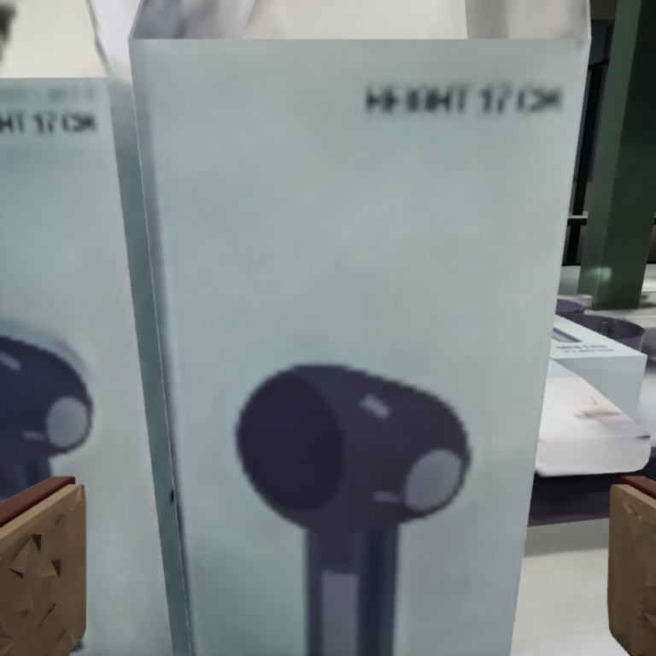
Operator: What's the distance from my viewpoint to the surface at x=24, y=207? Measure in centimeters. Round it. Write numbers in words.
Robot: Ten centimetres.
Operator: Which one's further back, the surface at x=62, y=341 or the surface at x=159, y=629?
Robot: The surface at x=159, y=629.
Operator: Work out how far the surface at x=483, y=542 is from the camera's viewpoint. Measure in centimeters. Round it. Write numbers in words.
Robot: Ten centimetres.
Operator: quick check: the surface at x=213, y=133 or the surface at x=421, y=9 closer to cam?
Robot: The surface at x=213, y=133.
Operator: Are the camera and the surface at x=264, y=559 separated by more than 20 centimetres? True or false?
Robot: False.
